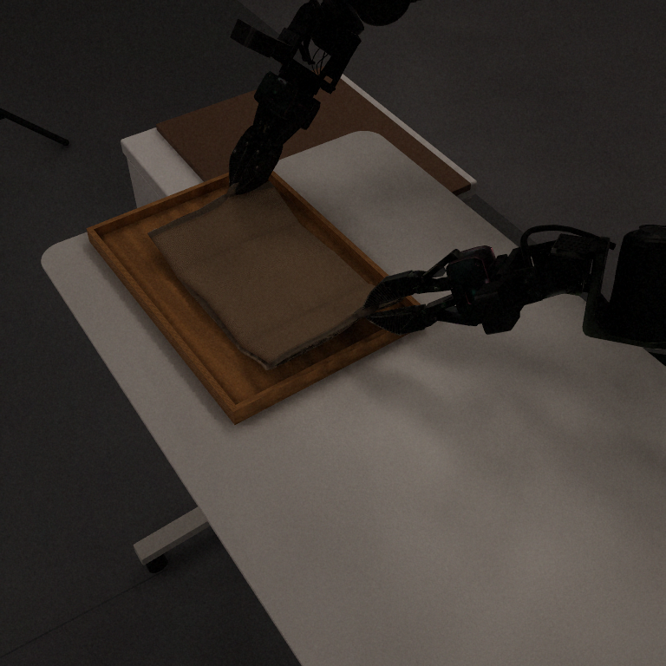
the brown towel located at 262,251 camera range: 1.3 m
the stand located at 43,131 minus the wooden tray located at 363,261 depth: 1.5 m
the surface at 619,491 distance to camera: 1.0 m
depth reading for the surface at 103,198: 2.7 m
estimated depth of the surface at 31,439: 2.1 m
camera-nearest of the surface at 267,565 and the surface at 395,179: the surface at 267,565
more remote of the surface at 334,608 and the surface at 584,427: the surface at 584,427
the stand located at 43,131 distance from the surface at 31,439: 1.2 m
